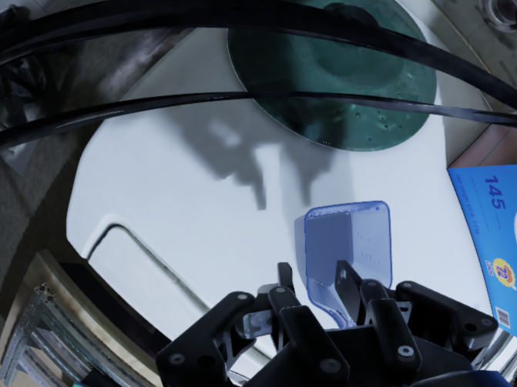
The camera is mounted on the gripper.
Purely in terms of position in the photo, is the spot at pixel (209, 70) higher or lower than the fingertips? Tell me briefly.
The spot at pixel (209, 70) is higher in the photo.
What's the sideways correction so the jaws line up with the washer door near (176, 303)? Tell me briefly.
For the washer door near (176, 303): 12.2 centimetres to the left.
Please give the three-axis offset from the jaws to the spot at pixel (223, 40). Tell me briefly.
Move 7.2 centimetres to the left, 20.0 centimetres up and 8.6 centimetres forward.
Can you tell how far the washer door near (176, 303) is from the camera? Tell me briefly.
Close to 24.4 centimetres.
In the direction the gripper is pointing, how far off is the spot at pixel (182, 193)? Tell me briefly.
Close to 6.4 centimetres.
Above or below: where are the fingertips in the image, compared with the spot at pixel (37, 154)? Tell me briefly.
The fingertips appear below the spot at pixel (37, 154) in the image.
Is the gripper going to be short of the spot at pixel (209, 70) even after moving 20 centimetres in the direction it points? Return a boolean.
false
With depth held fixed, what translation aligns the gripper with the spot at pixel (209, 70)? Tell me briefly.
Just 8.3 centimetres to the left and 16.4 centimetres up.
